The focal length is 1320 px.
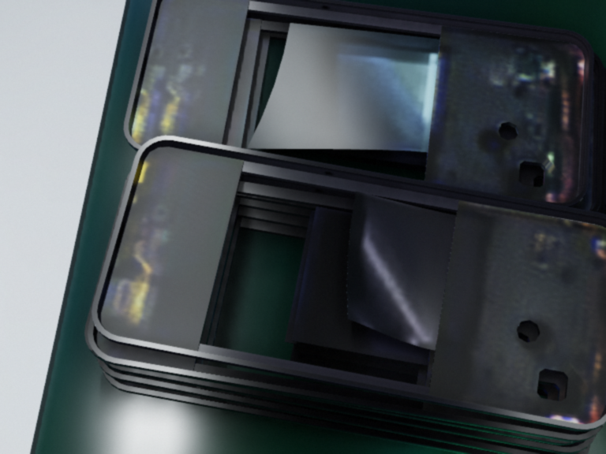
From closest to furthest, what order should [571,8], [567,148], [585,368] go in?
[585,368] < [567,148] < [571,8]

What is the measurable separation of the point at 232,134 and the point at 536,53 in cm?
11.5

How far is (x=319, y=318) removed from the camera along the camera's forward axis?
1.370 feet

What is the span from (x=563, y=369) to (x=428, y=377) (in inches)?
1.62

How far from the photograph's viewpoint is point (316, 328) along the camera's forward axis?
41.6 centimetres

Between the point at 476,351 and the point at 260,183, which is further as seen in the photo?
the point at 260,183

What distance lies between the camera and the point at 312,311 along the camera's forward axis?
419 millimetres

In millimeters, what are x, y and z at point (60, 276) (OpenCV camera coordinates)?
(-82, 17, 449)

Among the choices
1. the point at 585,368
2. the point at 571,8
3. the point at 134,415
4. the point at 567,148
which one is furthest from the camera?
the point at 571,8

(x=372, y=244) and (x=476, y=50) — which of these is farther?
(x=476, y=50)

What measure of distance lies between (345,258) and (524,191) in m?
0.072

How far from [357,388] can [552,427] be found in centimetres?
6.1

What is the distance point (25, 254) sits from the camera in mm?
452

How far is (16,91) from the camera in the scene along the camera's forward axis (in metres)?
0.481

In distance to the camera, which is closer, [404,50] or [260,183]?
[260,183]

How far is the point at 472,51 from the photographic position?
0.480m

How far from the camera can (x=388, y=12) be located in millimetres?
484

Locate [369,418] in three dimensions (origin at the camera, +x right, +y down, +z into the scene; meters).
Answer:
(0.021, 0.062, 0.425)

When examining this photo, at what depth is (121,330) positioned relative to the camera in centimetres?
40.5

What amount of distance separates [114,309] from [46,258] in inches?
2.13

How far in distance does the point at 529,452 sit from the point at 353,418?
5.7 cm

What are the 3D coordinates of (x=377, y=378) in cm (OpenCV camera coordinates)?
(2.3, 4.6, 40.2)

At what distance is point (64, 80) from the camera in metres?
0.484
